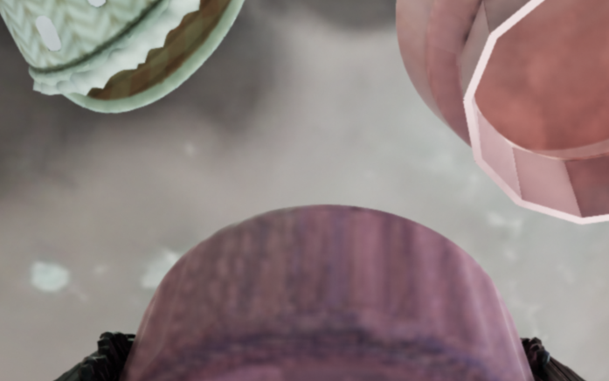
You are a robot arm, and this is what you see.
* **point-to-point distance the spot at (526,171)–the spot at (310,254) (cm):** 8
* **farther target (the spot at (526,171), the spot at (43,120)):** spot at (43,120)
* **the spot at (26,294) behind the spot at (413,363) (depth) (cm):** 28
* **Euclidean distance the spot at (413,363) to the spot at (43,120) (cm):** 27
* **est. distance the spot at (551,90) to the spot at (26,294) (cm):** 27
